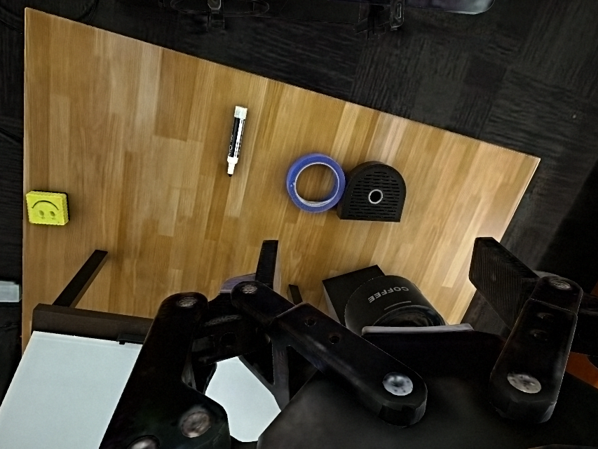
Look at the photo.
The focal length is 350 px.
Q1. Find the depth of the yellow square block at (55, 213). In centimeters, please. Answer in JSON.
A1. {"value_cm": 57.5}

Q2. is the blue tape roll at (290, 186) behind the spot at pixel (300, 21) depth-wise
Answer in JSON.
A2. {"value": false}

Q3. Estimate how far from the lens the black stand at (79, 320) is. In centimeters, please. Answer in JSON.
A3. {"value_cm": 46.0}

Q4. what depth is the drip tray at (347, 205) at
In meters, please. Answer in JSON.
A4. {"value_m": 0.644}

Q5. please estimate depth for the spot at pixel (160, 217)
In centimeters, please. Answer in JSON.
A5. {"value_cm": 62.6}

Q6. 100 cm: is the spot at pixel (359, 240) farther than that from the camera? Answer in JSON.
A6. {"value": false}

